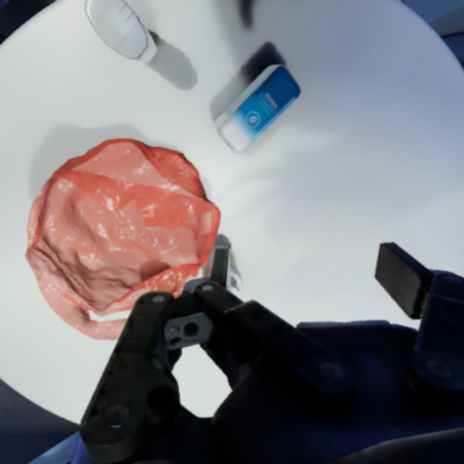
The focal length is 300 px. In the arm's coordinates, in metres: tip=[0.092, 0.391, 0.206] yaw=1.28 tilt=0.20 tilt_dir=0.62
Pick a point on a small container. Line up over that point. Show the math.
Small container: pixel (234, 124)
Going straight down, the gripper lands at: (229, 150)
Offset right in the picture ~ -0.002 m
Offset up in the picture ~ 0.040 m
Picture right, in the arm's axes = (cos(yaw), sin(yaw)) = (cos(1.28), sin(1.28)) = (0.287, 0.958)
Picture up, in the arm's axes = (-sin(yaw), cos(yaw)) = (-0.958, 0.287)
Move = offset right * picture right + offset up * picture up = -0.002 * (0.287, 0.958) + 0.040 * (-0.958, 0.287) = (-0.039, 0.010) m
Target = tip + move = (0.092, 0.391) + (-0.039, 0.010) = (0.053, 0.401) m
Length of the move = sqrt((-0.039)**2 + 0.010**2) = 0.040 m
Lined up before the move (within 0.02 m)? 0.040 >= 0.02, so no
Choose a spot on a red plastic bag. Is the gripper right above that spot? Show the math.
Red plastic bag: pixel (119, 229)
Going straight down, the gripper lands at: (229, 150)
Offset right in the picture ~ -0.162 m
Offset up in the picture ~ -0.096 m
Picture right, in the arm's axes = (cos(yaw), sin(yaw)) = (cos(1.28), sin(1.28)) = (0.287, 0.958)
Picture up, in the arm's axes = (-sin(yaw), cos(yaw)) = (-0.958, 0.287)
Move = offset right * picture right + offset up * picture up = -0.162 * (0.287, 0.958) + (-0.096) * (-0.958, 0.287) = (0.045, -0.183) m
Target = tip + move = (0.092, 0.391) + (0.045, -0.183) = (0.137, 0.208) m
Length of the move = sqrt(0.045**2 + (-0.183)**2) = 0.188 m
Lined up (within 0.02 m)? 0.188 >= 0.02, so no
